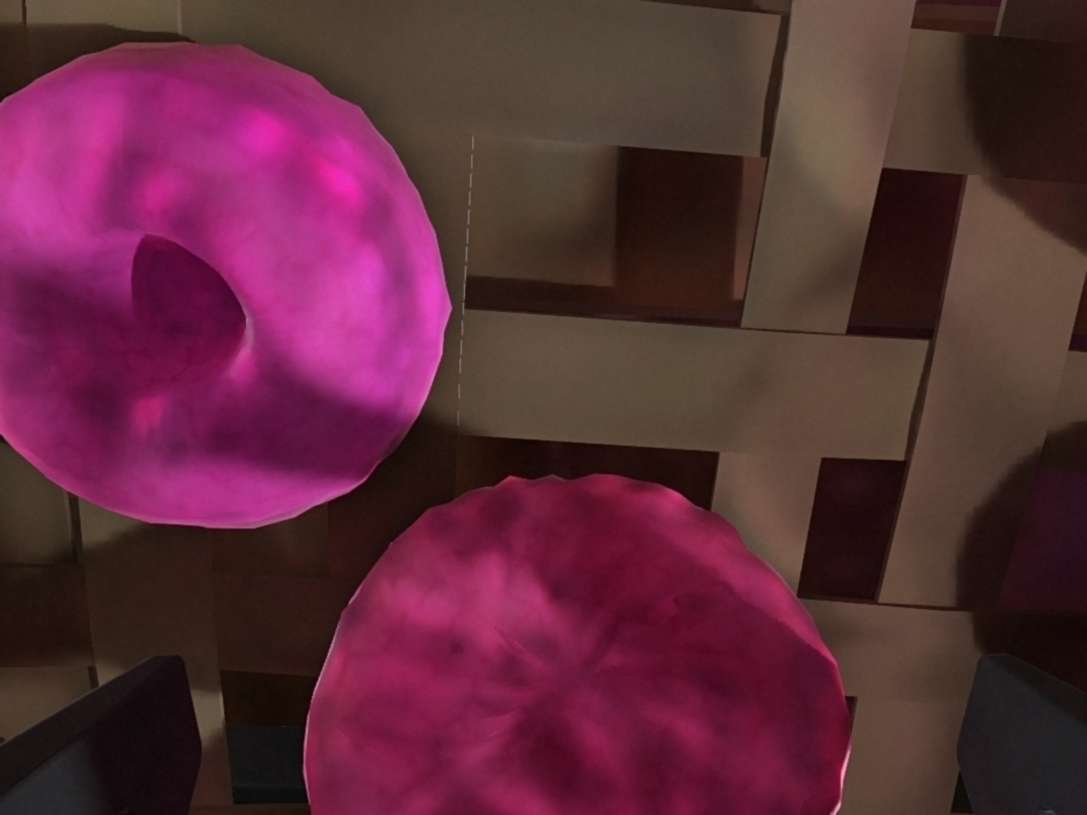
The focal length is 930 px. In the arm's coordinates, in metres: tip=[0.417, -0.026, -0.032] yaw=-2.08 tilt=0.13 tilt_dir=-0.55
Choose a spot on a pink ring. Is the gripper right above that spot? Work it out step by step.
Pink ring: at (196, 387)
Going straight down, the gripper lands at: (575, 641)
Error right in the image: about -0.040 m
Error up in the image: about 0.031 m
Image right, in the arm's axes = (cos(yaw), sin(yaw)) = (cos(-2.08), sin(-2.08)) = (-0.487, -0.873)
Image up, in the arm's axes = (-sin(yaw), cos(yaw)) = (0.873, -0.487)
Move = error right * image right + error up * image up = -0.040 * (-0.487, -0.873) + 0.031 * (0.873, -0.487) = (0.047, 0.020) m
Target = tip + move = (0.417, -0.026) + (0.047, 0.020) = (0.464, -0.006) m
Length of the move = sqrt(0.047^2 + 0.020^2) = 0.051 m
Lined up (within 0.02 m)? 0.051 >= 0.02, so no
